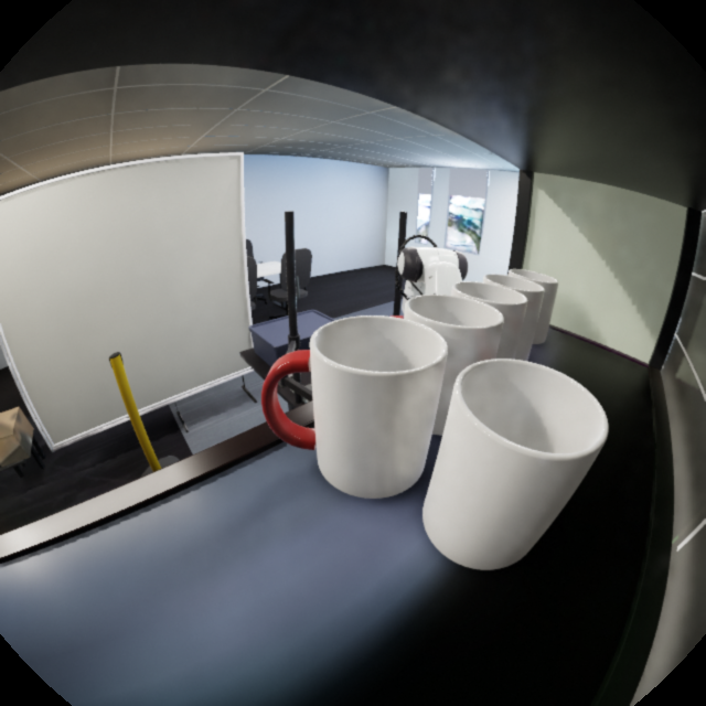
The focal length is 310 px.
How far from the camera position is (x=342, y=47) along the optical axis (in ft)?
0.367

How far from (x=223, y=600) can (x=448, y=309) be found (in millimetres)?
284

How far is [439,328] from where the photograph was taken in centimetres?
21.0

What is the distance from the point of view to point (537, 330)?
15.97 inches

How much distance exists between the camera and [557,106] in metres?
0.139

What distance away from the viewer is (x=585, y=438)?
12.7cm

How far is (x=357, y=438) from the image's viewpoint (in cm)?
16.8

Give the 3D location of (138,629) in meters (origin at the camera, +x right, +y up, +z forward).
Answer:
(-0.115, -0.148, 0.089)

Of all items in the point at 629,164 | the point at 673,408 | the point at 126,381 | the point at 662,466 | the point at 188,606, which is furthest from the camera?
the point at 126,381

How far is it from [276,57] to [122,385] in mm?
1875

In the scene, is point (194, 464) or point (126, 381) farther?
point (126, 381)

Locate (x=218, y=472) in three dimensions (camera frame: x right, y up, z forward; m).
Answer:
(-0.099, -0.089, 0.204)

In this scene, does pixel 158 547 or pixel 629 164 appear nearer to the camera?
pixel 158 547

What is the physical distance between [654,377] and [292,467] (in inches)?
20.45

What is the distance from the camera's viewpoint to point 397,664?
0.307 feet

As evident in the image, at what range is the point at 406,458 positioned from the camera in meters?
0.178

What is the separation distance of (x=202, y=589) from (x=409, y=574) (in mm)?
117
